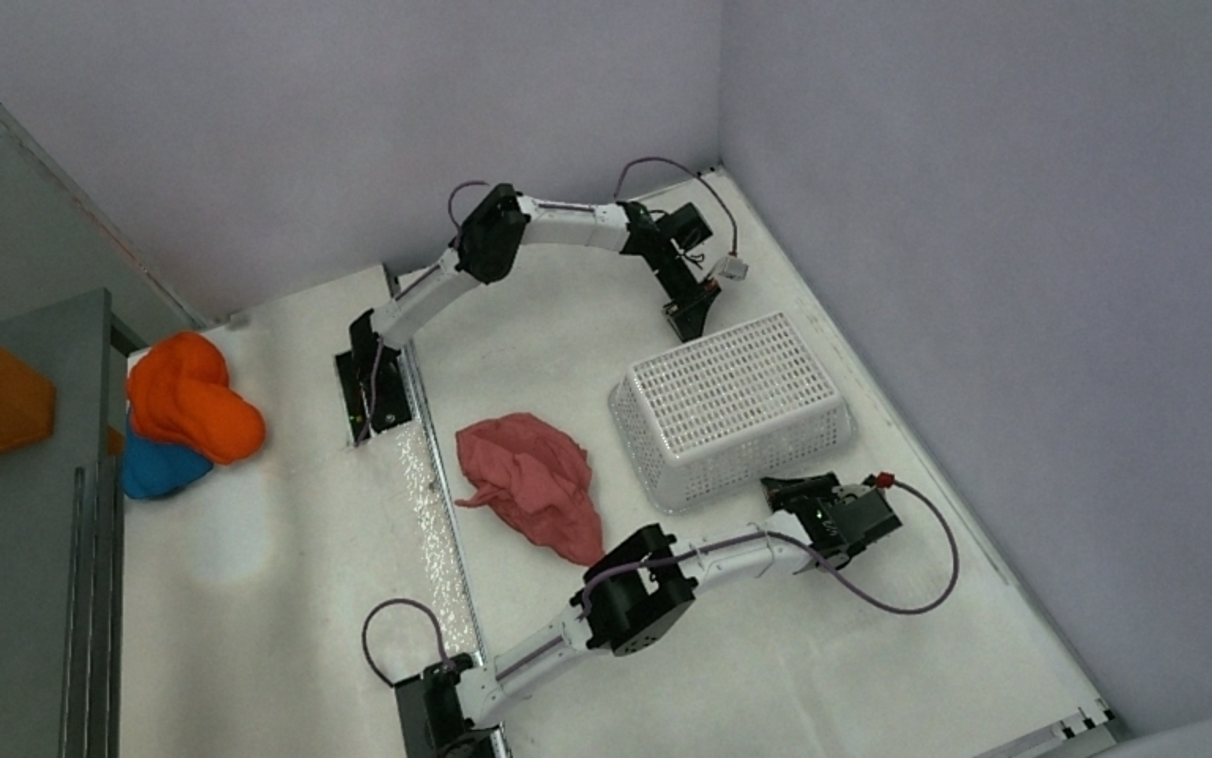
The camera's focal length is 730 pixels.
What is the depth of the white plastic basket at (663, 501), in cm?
113.5
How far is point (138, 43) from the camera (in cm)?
100.6
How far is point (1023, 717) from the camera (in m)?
0.916
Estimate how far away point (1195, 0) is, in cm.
52.1
